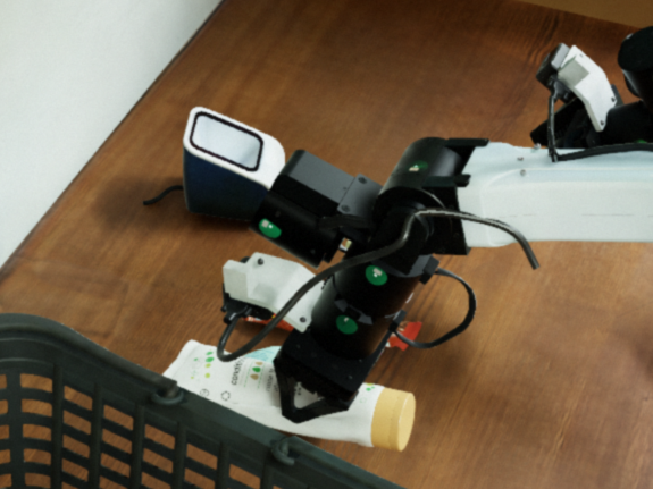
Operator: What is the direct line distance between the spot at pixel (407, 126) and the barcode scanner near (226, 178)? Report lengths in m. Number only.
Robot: 0.30
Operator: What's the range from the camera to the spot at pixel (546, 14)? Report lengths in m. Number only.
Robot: 2.29
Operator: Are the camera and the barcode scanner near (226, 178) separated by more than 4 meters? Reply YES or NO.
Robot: NO.
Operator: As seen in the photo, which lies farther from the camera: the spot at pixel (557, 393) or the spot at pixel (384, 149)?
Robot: spot at pixel (384, 149)
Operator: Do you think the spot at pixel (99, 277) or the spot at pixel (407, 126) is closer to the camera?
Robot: spot at pixel (99, 277)
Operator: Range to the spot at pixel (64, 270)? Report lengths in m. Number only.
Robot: 1.78
